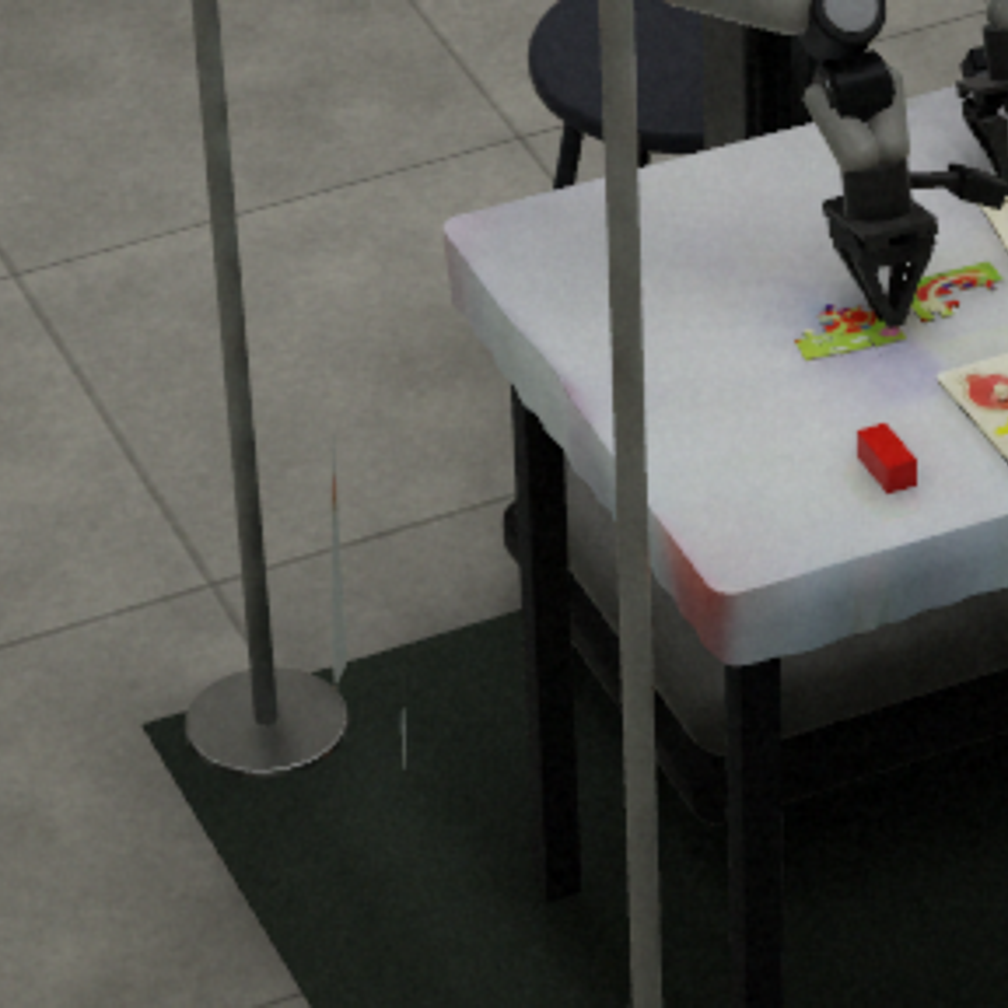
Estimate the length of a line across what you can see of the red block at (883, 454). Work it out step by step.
Physical span ≈ 6.5 cm
Opposite edges: (861, 427), (910, 486)
Apparent span = √((910 − 861)² + (486 − 427)²) = 77 px
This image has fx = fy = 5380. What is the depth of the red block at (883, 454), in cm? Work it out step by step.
Distance = focal length × physical span ÷ apparent span = 5380 × 6.5 ÷ 77 = 454.2 cm
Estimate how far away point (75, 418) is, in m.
5.648
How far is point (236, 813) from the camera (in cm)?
514.0
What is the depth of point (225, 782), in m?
5.177
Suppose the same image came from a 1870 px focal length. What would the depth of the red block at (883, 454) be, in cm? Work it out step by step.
Distance = focal length × physical span ÷ apparent span = 1870 × 6.5 ÷ 77 = 157.9 cm
